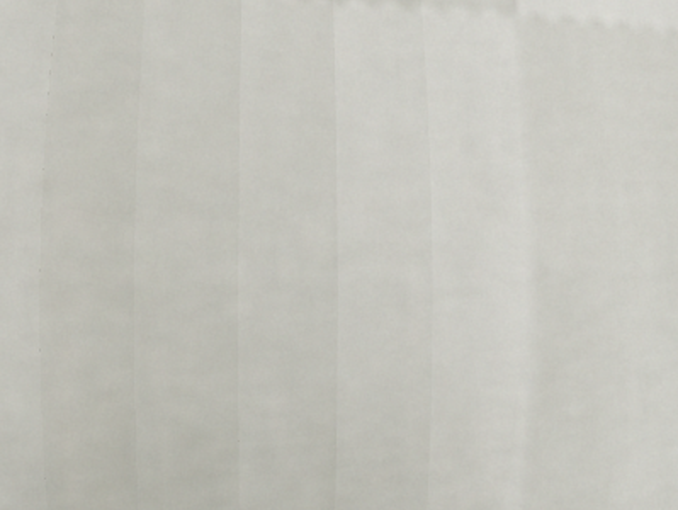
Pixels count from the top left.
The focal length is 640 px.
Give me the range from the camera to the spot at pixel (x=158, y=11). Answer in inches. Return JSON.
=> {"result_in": 4.4}
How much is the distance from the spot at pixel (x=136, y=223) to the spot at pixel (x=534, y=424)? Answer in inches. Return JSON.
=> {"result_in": 3.6}
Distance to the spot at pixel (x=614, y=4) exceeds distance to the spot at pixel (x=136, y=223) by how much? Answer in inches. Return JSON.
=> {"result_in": 1.1}
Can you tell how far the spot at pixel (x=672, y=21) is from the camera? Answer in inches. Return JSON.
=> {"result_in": 5.4}
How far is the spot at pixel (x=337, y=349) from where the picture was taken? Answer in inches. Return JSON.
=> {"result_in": 4.9}
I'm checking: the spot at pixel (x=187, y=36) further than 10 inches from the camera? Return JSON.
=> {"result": false}
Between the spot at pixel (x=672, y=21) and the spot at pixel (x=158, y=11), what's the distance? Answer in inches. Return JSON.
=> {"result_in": 4.8}
